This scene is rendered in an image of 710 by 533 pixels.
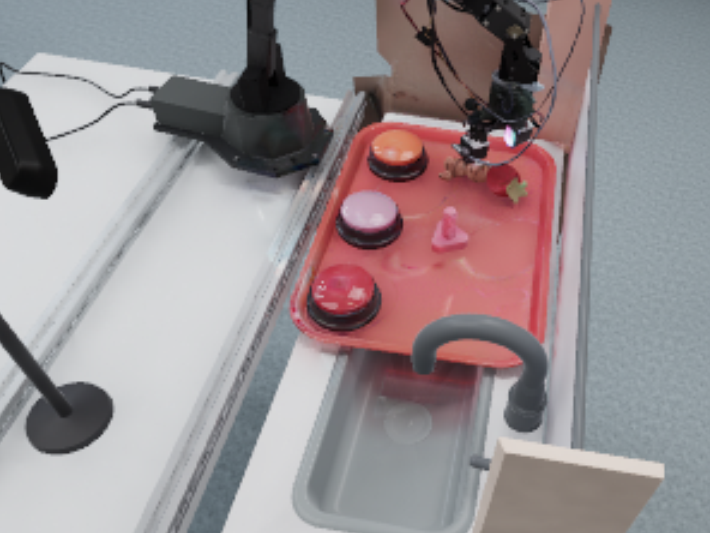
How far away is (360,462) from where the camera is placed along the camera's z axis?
749 millimetres

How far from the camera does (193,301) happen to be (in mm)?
830

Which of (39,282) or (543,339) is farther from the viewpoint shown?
(39,282)

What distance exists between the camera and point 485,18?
0.72 meters

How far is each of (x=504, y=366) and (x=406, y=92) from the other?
50.4 cm

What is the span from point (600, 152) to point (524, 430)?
5.470ft

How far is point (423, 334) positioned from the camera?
0.63m

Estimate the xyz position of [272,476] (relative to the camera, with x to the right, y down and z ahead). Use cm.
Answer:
(-7.7, 20.9, 68.5)

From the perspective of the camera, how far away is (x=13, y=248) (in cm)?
90.3

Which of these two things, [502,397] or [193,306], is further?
[193,306]

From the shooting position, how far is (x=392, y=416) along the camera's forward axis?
78.3 cm

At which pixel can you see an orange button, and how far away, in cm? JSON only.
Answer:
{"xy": [387, 152], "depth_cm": 93.9}

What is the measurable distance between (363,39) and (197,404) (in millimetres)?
2161

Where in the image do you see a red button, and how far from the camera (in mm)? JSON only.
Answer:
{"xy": [344, 289], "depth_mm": 777}

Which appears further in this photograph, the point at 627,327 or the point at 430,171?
the point at 627,327

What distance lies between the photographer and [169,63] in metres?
2.53

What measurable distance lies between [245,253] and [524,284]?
352 millimetres

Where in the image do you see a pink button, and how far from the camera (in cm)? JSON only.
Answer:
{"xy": [368, 212], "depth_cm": 85.8}

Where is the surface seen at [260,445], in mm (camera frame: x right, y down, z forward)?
(-91, 184, 708)

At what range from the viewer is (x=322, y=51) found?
2.56 m
